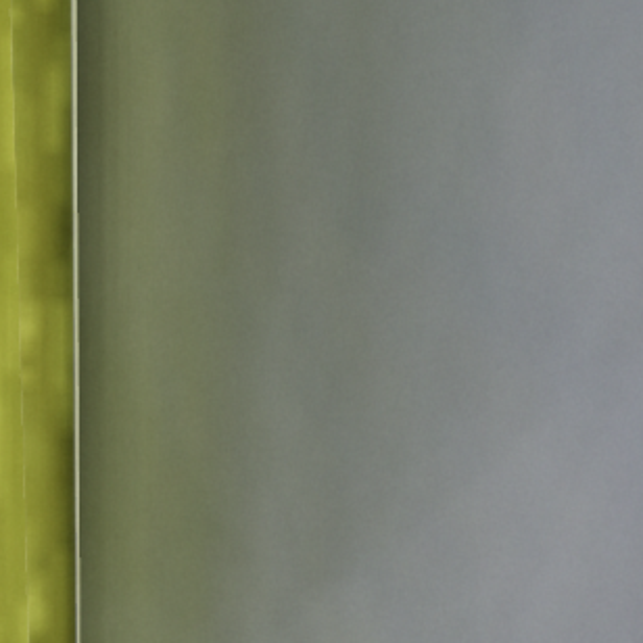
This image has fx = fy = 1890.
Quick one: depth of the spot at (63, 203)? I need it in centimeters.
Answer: 7.2
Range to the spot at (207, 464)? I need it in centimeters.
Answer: 9.8
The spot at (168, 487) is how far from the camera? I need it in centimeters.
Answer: 10.0
